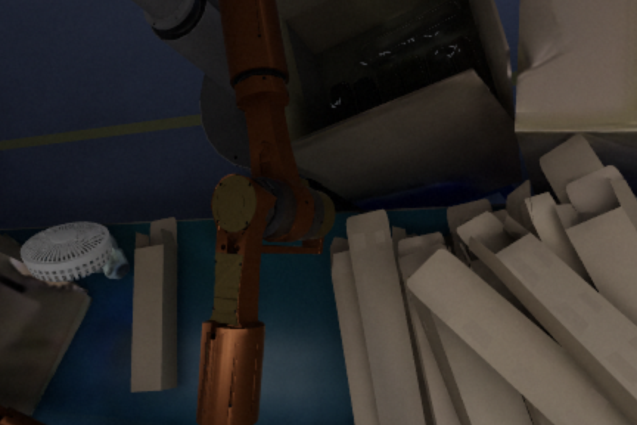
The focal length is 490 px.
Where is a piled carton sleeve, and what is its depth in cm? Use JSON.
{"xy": [625, 372], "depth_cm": 46.6}
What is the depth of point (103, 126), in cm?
220.8
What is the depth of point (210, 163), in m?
1.972
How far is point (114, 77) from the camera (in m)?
2.243
